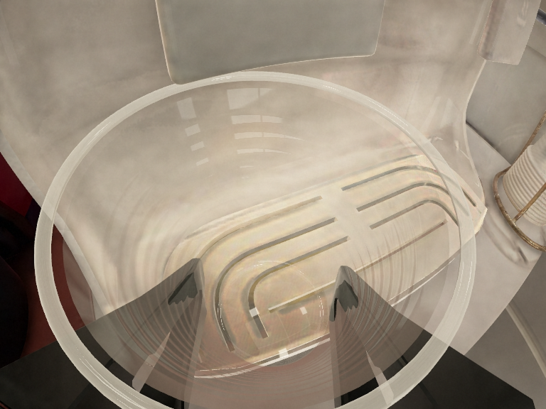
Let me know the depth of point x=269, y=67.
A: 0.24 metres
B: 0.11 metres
B: 0.11 metres
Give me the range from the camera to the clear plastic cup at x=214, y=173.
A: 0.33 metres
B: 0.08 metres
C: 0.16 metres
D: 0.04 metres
B: 0.08 metres
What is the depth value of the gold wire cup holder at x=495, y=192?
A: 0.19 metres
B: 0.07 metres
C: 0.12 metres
A: 0.19 metres
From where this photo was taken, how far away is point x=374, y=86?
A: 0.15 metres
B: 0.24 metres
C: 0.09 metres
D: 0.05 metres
A: 0.15 metres
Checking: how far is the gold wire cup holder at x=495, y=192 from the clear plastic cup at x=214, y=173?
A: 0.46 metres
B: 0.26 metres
B: 0.26 metres
